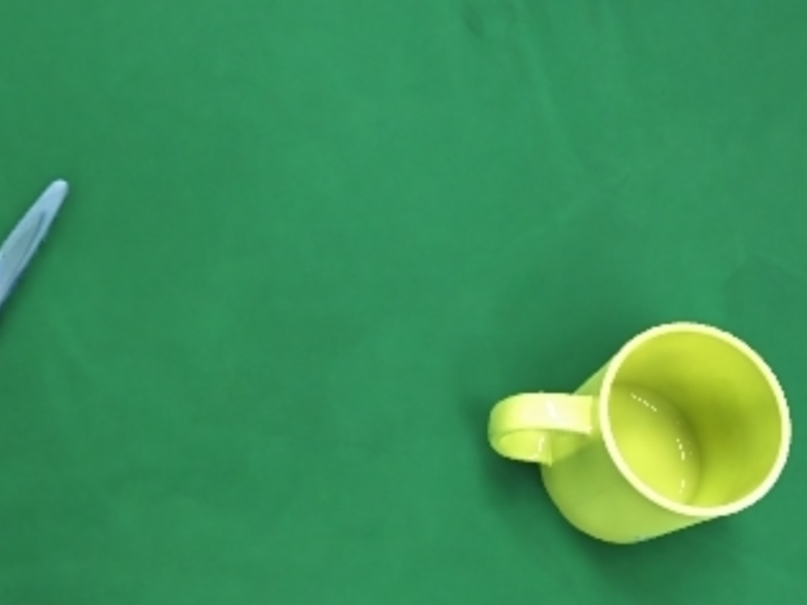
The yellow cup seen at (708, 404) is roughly eight centimetres across.
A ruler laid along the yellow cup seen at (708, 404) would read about twelve centimetres.
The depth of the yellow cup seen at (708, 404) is fifty centimetres.
